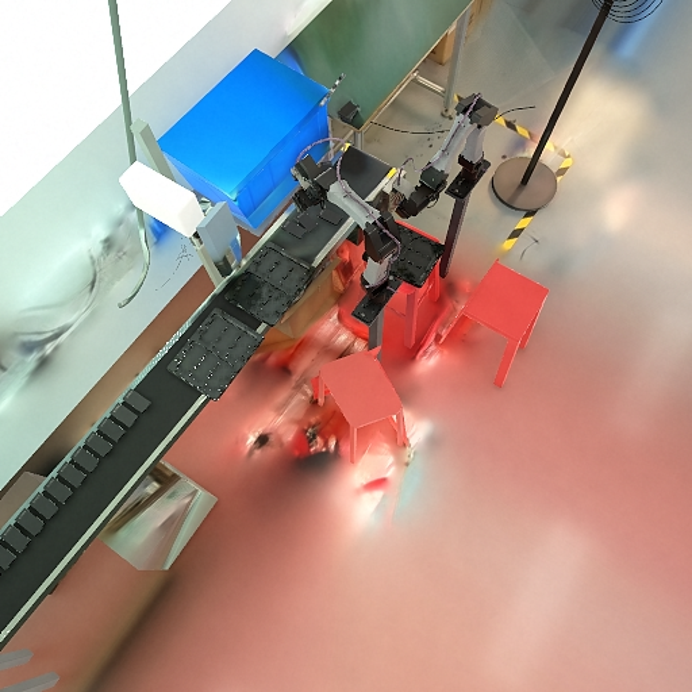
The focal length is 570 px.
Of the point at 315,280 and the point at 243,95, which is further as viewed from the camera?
the point at 315,280

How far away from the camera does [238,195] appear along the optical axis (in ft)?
6.906

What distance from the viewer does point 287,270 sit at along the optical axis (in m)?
2.056

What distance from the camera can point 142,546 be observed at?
2.131m

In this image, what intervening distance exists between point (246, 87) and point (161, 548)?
1.820 metres

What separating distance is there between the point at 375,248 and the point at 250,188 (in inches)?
30.80

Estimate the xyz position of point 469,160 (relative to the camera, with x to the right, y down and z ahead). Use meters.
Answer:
(0.439, -0.659, 2.009)

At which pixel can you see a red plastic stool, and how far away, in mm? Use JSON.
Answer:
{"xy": [411, 314], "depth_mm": 2470}

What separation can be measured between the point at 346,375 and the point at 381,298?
353mm

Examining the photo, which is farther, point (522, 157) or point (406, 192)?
point (522, 157)

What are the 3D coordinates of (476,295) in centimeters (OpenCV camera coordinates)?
(52.0, -20.2, 225.9)

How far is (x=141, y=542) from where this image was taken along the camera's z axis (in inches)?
84.09

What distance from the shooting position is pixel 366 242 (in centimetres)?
160.5

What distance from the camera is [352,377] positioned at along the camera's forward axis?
2.121m

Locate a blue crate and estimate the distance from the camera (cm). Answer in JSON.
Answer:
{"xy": [249, 160], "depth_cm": 207.8}

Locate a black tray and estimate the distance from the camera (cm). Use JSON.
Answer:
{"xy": [202, 368], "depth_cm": 193.0}

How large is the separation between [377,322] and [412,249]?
398 mm

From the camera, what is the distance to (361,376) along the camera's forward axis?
2.121 metres

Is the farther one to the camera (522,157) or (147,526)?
(522,157)

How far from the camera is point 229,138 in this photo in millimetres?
2117
